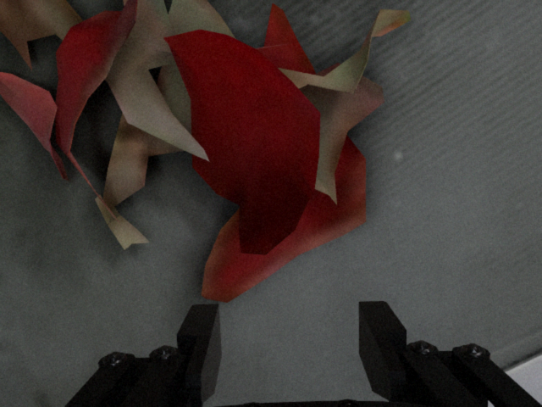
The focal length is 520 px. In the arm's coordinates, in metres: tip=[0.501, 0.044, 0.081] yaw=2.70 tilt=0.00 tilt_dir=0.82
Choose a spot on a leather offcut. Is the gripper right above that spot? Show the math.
Leather offcut: pixel (275, 174)
Going straight down, the gripper lands at: (285, 273)
Offset right in the picture ≈ -0.003 m
Offset up in the picture ≈ 0.039 m
Picture right, in the arm's axes = (cos(yaw), sin(yaw)) = (cos(2.70), sin(2.70)) = (-0.904, 0.427)
Picture up, in the arm's axes = (-sin(yaw), cos(yaw)) = (-0.427, -0.904)
Move = offset right × picture right + offset up × picture up = -0.003 × (-0.904, 0.427) + 0.039 × (-0.427, -0.904) = (-0.014, -0.037) m
Target = tip + move = (0.501, 0.044) + (-0.014, -0.037) = (0.487, 0.007) m
Distance to move = √((-0.014)² + (-0.037)²) = 0.040 m
Lined up (within 0.02 m)? 0.040 ≥ 0.02, so no
